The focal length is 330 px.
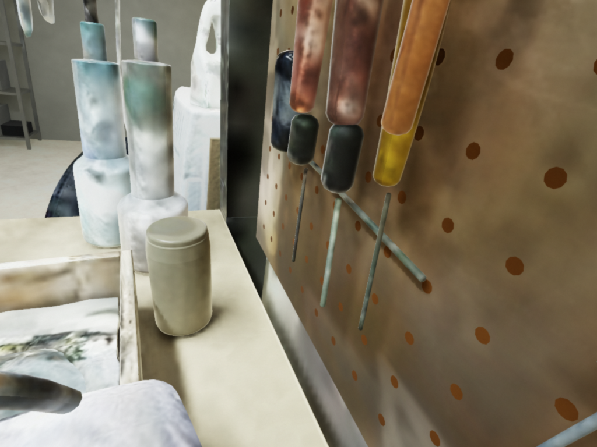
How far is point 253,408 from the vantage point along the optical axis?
159 millimetres

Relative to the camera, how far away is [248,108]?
29.4 centimetres

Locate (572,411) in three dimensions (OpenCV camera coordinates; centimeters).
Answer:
(6.6, 4.5, 8.1)

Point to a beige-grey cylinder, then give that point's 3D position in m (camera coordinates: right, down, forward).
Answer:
(177, 268), at (-0.061, 0.023, 0.169)

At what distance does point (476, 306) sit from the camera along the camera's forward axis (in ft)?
0.344

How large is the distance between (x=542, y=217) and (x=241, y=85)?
0.255 metres

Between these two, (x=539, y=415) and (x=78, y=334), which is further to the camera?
(x=78, y=334)

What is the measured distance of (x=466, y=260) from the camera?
0.352ft

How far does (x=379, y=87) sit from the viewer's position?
0.144 meters

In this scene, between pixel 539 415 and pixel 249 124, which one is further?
pixel 249 124

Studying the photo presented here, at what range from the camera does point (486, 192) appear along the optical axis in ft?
0.326

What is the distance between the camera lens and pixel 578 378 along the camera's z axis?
0.079 meters

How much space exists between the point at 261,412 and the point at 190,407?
33 millimetres

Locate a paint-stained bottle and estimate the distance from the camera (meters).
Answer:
(108, 155), 0.251 meters

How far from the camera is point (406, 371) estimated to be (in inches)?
5.45

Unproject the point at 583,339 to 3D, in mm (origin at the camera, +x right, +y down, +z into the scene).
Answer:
(66, 27, 78)

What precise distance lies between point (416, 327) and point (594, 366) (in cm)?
5.9

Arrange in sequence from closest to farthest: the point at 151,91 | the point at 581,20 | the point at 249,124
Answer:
the point at 581,20 → the point at 151,91 → the point at 249,124

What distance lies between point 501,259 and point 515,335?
0.070 ft
